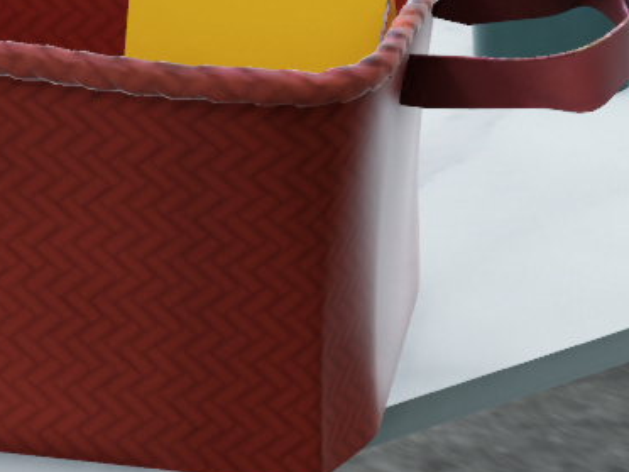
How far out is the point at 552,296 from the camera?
3.810 ft

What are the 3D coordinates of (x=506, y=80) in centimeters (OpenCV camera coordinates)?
(6.8, -5.5, 96.7)

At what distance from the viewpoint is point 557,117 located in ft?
4.557

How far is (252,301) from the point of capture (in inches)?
37.61

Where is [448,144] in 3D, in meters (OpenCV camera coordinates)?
(0.066, -0.045, 1.348)

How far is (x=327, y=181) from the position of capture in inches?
36.54

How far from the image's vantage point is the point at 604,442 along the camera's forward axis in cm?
276.4

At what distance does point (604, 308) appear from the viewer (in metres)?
1.150

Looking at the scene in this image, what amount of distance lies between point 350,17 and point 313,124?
0.266 ft

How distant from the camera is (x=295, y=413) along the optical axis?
3.200 feet

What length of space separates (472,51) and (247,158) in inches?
21.32

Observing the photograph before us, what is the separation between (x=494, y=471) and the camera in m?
2.699

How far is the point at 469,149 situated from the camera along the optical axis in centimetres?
134.1

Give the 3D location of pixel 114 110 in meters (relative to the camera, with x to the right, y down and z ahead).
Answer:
(-0.068, -0.043, 0.923)

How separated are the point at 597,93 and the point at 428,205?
30.0 cm

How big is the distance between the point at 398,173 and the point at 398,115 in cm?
3.8
